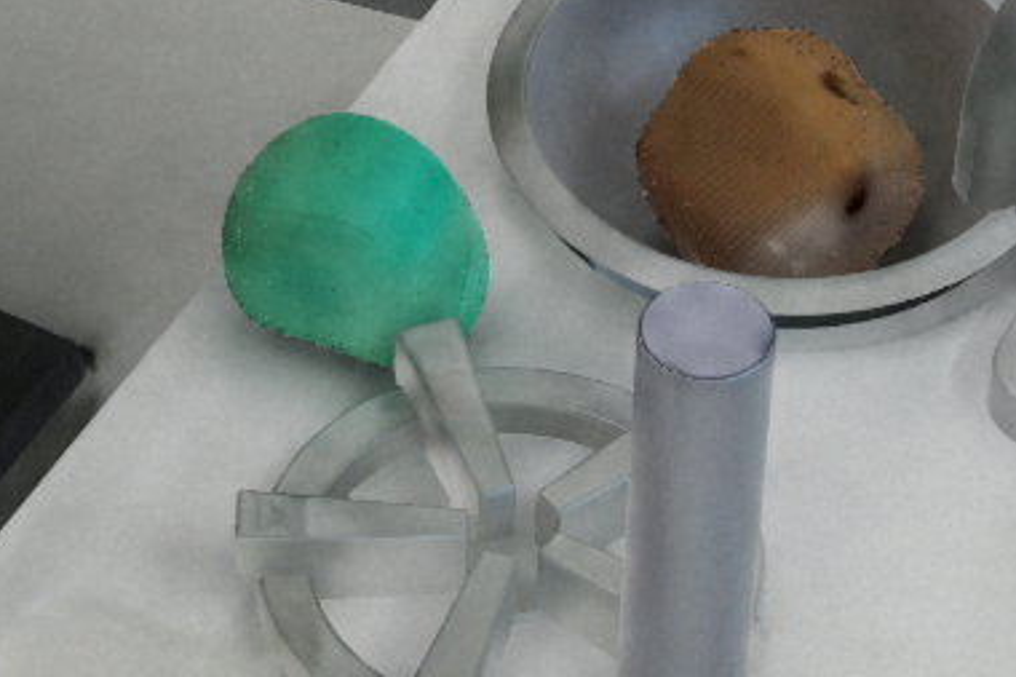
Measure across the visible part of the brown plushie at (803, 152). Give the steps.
Actual size ≈ 8.0 cm
Edges: (636, 152), (919, 152)
Size in the image = 919 - 636 = 283 px
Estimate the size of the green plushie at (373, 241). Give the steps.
Actual size ≈ 7.3 cm
Edges: (233, 190), (488, 283)
Size in the image = sqrt((488 - 233)^2 + (283 - 190)^2) = 271 px
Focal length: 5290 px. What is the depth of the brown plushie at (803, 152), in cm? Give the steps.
Depth = focal length * actual size / size in the image = 5290 * 8.0 / 283 = 149.5 cm
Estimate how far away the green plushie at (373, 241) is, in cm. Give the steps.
Depth = focal length * actual size / size in the image = 5290 * 7.3 / 271 = 142.5 cm
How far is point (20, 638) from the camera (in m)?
1.358
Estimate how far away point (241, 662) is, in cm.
135.2
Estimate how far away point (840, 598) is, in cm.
136.9
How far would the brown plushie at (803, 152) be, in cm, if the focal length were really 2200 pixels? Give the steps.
Depth = focal length * actual size / size in the image = 2200 * 8.0 / 283 = 62.2 cm
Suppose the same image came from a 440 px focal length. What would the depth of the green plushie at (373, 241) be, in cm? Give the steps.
Depth = focal length * actual size / size in the image = 440 * 7.3 / 271 = 11.9 cm
